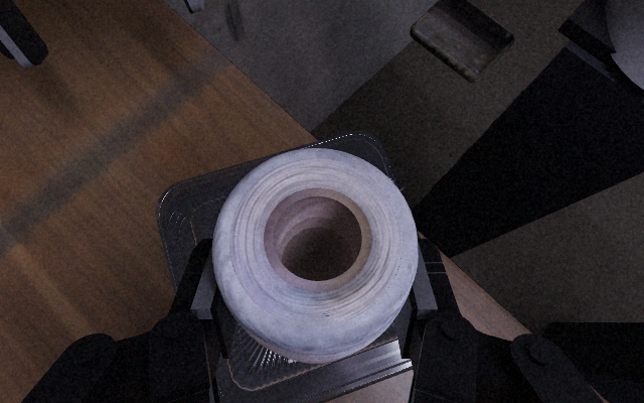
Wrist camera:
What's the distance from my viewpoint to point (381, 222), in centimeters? 9 centimetres
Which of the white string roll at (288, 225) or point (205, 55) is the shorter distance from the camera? the white string roll at (288, 225)
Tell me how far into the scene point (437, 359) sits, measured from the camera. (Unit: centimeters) 9 centimetres
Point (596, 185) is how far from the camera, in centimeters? 45 centimetres
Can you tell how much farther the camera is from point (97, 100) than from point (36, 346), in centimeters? 5 centimetres
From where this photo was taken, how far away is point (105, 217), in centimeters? 30 centimetres
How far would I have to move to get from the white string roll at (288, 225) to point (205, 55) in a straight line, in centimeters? 29 centimetres
